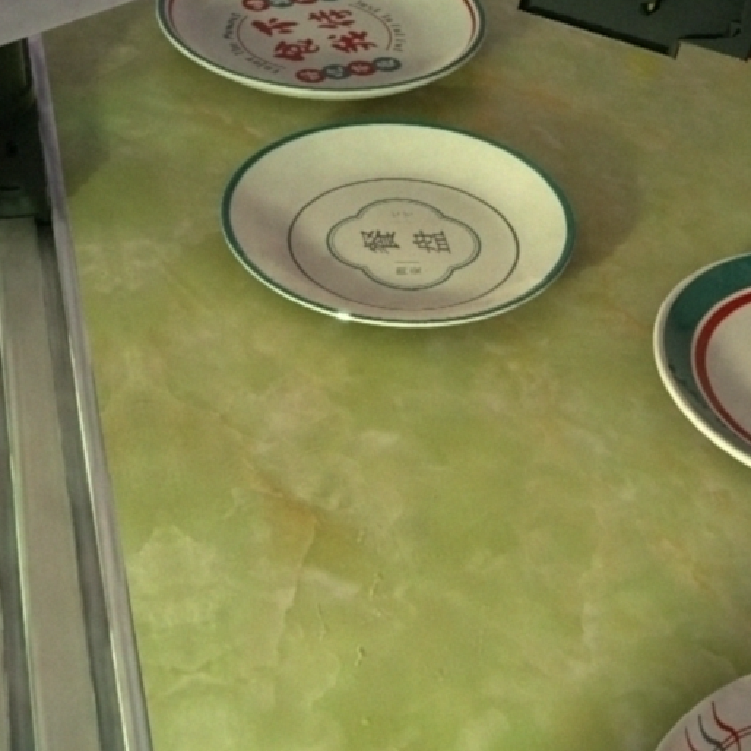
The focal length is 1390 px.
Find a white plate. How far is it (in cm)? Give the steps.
Position in the image: (422, 208)
Endpoints: (222, 223), (575, 223)
Size in the image = 575 - 222 = 353 px
Real size ≈ 17.9 cm
Depth = focal length × real size / size in the image = 1390 × 17.9 / 353 = 70.5 cm
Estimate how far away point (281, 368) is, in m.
0.644
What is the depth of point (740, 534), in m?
0.595
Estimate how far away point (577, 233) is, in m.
0.748
